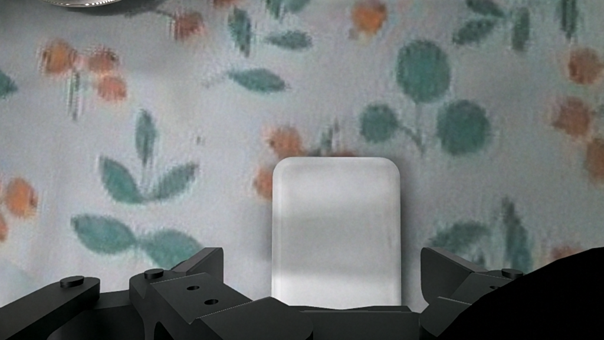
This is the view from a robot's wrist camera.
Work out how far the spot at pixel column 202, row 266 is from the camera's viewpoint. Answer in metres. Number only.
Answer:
0.10
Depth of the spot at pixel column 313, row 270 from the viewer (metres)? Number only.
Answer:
0.14
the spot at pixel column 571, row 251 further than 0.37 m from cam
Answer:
no
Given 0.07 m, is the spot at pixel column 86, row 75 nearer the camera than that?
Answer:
no
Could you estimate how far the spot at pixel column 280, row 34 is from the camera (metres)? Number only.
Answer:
0.17
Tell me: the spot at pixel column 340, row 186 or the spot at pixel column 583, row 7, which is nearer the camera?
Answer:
spot at pixel column 340, row 186
